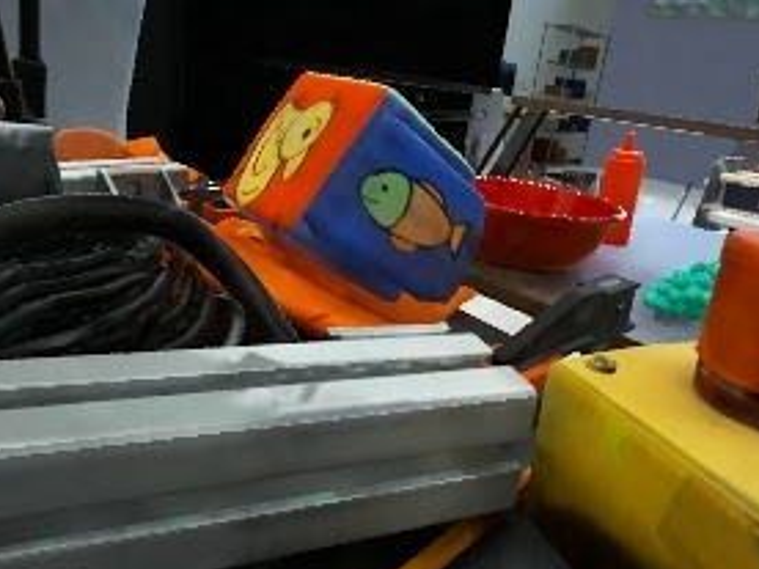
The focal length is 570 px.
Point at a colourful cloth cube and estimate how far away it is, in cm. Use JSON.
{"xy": [372, 226], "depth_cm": 24.1}
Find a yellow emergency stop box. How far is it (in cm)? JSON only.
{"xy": [642, 476], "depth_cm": 13.4}
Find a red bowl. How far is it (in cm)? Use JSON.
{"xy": [526, 218], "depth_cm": 40.3}
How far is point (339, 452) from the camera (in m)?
0.13
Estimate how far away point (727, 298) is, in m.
0.14
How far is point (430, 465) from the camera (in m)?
0.16
